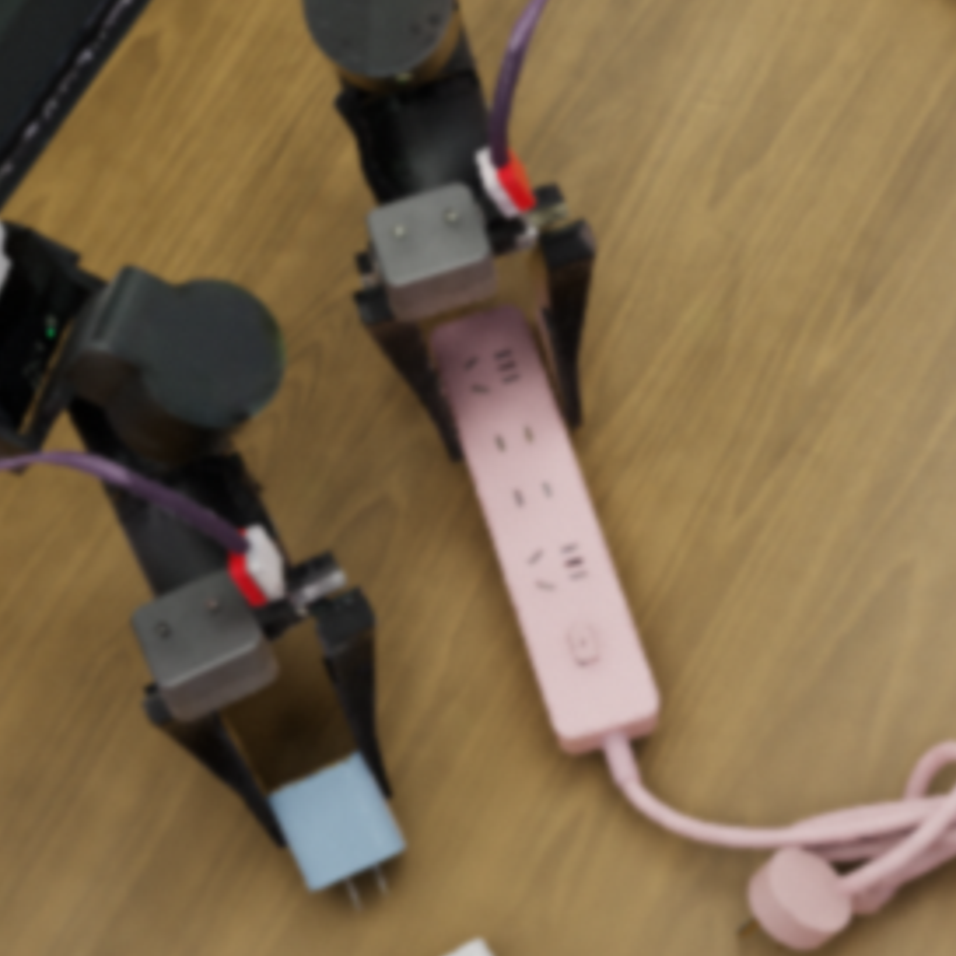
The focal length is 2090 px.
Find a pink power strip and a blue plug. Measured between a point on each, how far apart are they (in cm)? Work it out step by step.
Pink power strip: pixel (576, 632), depth ≈ 86.8 cm
Blue plug: pixel (348, 842), depth ≈ 85.1 cm
Difference in the image plane ≈ 12.8 cm
Depth difference = 86.8 − 85.1 = 1.7 cm
Distance = √(difference in the image plane² + depth difference²) = √(12.8² + 1.7²) = 12.9 cm
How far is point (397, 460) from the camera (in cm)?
95.2
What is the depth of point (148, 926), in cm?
88.7
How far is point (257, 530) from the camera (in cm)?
73.5
